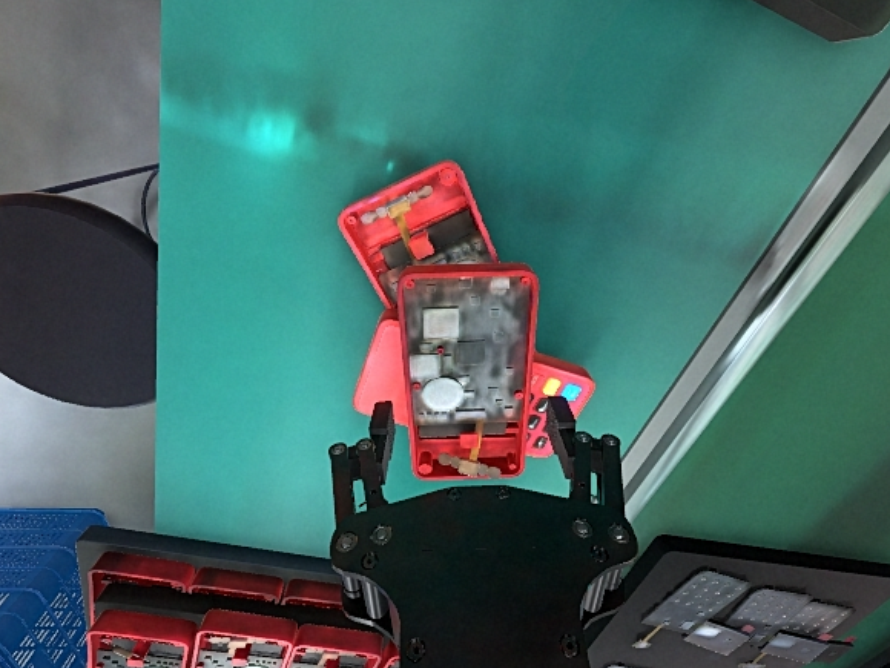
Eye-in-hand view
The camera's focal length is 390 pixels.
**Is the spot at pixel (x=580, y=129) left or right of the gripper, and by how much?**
5.2 cm right

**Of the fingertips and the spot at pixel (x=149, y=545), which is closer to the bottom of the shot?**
The spot at pixel (x=149, y=545)

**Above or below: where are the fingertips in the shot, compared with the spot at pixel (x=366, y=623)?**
Above

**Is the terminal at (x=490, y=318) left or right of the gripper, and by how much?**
0.9 cm right

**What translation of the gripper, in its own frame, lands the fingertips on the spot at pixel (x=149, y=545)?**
22.3 cm left, 15.1 cm down and 4.2 cm forward

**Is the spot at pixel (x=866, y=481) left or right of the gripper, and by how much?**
32.3 cm right

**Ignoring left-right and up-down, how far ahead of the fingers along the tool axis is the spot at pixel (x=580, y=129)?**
5.8 cm

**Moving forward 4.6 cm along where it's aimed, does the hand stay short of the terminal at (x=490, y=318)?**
No

